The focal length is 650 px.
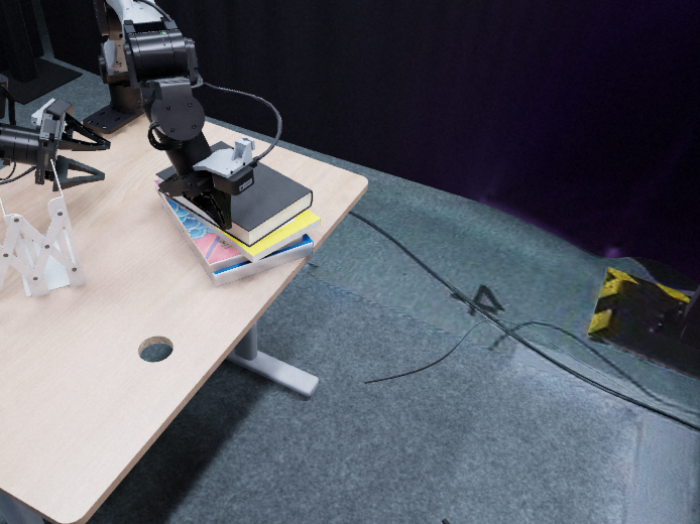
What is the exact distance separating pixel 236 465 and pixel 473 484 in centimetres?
56.2

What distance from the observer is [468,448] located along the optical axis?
1.605m

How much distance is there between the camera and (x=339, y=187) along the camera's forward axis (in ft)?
4.079

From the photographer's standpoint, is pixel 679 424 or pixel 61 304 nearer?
pixel 61 304

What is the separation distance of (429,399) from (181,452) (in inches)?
25.10

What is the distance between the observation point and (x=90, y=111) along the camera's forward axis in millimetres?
2610

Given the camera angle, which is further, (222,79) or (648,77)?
(222,79)

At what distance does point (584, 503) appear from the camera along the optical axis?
4.990 ft

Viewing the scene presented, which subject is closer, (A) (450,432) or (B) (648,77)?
(A) (450,432)

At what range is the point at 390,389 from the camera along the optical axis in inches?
67.70

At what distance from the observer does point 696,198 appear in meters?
2.009

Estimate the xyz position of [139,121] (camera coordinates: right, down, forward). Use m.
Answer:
(-0.439, -0.294, 1.363)

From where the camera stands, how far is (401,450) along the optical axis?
1586 millimetres

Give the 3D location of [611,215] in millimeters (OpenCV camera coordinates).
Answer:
(848, -152, 2096)

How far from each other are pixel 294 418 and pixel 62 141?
0.910 meters

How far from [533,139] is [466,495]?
3.881 feet

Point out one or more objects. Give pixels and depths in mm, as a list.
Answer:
- light grey expandable bookend [62,256]: 950 mm
- yellow book [309,224]: 1055 mm

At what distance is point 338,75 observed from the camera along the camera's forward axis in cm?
227.1
